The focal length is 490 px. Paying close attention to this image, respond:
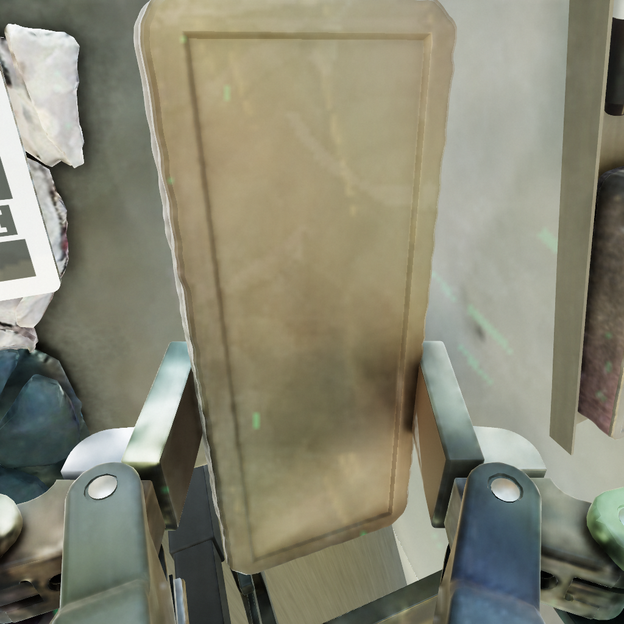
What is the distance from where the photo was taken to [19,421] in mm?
290

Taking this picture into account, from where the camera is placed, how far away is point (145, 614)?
0.062m

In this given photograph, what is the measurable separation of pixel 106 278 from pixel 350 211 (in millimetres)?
252

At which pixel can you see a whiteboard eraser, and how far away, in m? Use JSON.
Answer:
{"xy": [320, 117], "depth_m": 0.079}

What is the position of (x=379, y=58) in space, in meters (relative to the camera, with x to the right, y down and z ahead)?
(0.011, -0.041, 0.079)

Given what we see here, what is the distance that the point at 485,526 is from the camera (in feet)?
0.248

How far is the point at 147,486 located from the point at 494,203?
1.196 ft

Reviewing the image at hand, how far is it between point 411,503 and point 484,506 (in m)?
1.272

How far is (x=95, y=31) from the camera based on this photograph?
240 mm

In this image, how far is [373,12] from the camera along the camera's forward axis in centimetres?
7.4

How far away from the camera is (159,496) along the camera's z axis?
9.4 centimetres

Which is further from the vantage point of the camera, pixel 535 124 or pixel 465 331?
pixel 465 331

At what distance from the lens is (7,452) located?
294mm

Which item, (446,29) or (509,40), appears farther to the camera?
(509,40)

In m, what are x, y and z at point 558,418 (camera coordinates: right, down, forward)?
(0.129, 0.056, 0.255)

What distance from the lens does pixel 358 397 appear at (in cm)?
11.1

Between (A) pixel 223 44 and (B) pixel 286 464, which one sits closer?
(A) pixel 223 44

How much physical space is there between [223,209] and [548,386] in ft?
1.305
